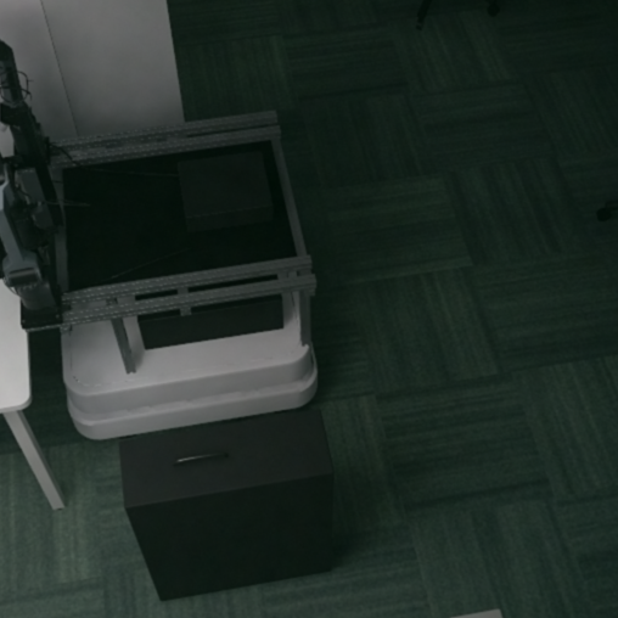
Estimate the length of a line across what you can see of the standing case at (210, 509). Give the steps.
Physical size ≈ 54.5 cm
Endpoints: (130, 523), (333, 489)
Size in the image = √((333 − 130)² + (523 − 489)²) = 206 px
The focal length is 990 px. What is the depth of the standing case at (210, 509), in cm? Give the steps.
Depth = focal length × physical size / size in the image = 990 × 54.5 / 206 = 261.9 cm
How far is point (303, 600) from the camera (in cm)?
311.4
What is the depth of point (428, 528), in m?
3.244
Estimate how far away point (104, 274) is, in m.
2.884
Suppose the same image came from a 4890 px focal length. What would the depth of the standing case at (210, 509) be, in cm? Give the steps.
Depth = focal length × physical size / size in the image = 4890 × 54.5 / 206 = 1293.7 cm
